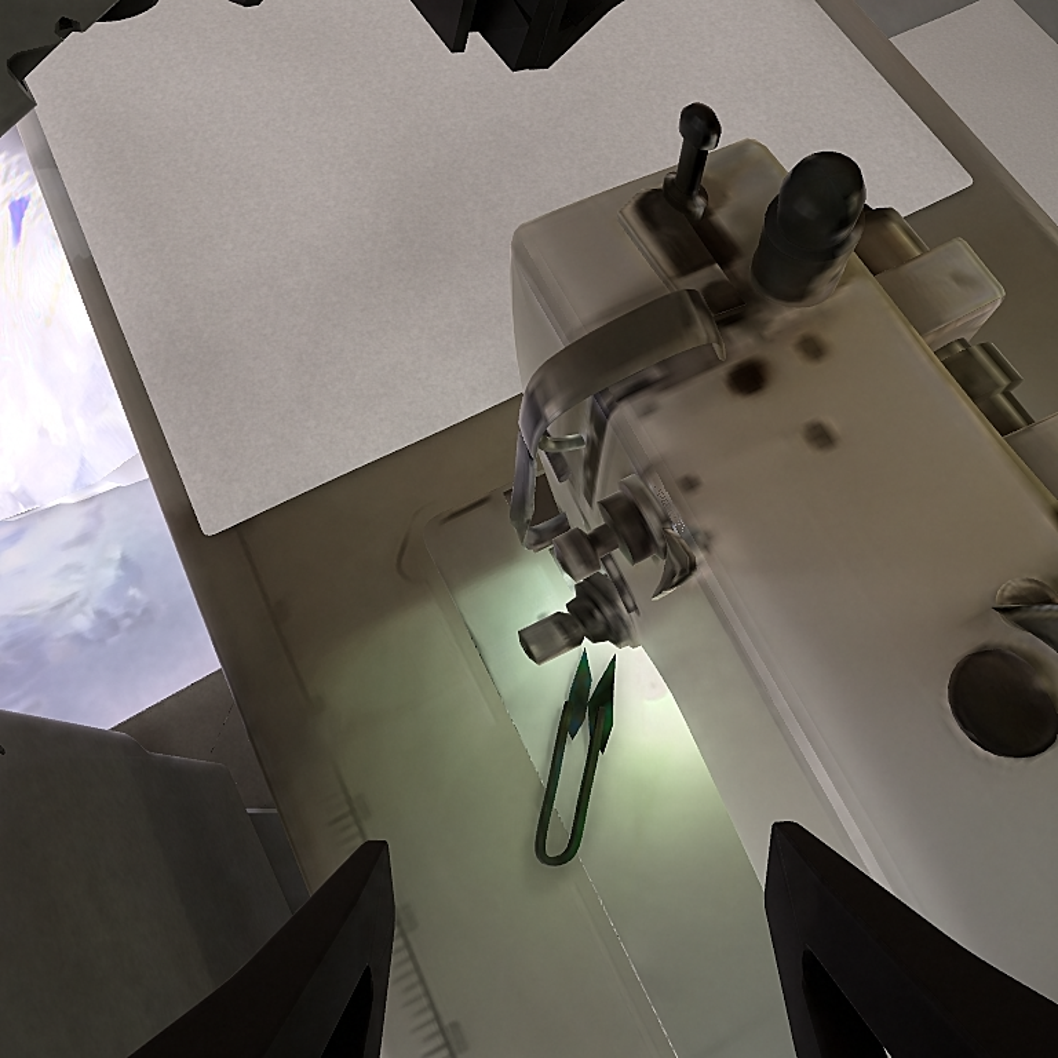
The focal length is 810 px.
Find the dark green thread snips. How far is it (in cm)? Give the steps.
Position in the image: (571, 715)
Edges: (550, 866), (595, 687)
Span in pixels = sqrt((595 - 550)**2 + (866 - 687)**2) = 185 px
Physical span ~ 8.0 cm
Depth = focal length * physical span / span in pixels = 810 * 8.0 / 185 = 35.0 cm
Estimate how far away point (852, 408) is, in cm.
18.3
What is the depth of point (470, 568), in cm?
40.4
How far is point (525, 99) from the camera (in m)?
0.495
